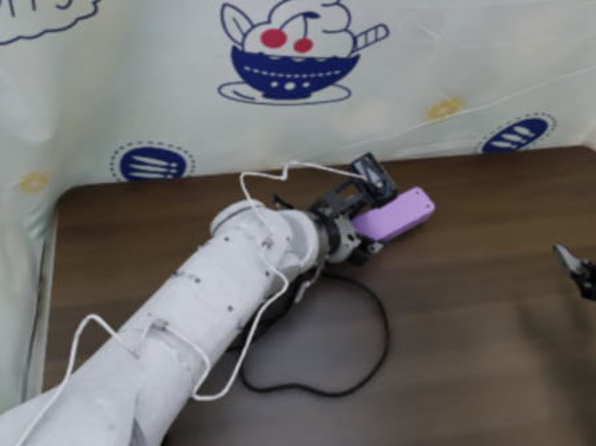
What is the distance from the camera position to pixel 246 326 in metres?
0.70

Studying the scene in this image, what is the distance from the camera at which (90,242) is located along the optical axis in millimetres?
755

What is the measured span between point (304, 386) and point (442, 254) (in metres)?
0.32

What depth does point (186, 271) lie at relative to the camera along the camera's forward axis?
0.43m

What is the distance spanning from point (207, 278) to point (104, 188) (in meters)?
0.46

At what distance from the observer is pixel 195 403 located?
66.1 centimetres

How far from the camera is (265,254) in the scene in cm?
48.4

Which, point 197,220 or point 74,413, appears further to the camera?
point 197,220

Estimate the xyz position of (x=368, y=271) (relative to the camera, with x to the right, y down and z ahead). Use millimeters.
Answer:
(114, 79, 774)

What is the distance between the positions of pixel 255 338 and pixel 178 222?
0.24 m

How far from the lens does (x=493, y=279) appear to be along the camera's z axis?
30.97 inches

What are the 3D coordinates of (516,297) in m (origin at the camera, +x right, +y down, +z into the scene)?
(0.355, 0.120, 0.776)

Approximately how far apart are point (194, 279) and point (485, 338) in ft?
1.68

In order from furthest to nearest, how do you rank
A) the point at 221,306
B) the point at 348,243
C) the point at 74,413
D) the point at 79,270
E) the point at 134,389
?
1. the point at 79,270
2. the point at 348,243
3. the point at 221,306
4. the point at 134,389
5. the point at 74,413

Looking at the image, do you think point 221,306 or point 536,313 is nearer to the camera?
point 221,306

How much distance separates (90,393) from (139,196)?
52.5 centimetres

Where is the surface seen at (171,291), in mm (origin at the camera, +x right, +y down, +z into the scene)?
(-109, 59, 413)

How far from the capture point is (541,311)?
2.520 ft

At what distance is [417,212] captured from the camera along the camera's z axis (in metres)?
0.75

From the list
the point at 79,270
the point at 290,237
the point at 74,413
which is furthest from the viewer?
the point at 79,270

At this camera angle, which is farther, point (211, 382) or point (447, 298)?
point (447, 298)

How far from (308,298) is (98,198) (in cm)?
38.6

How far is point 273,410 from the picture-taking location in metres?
0.67
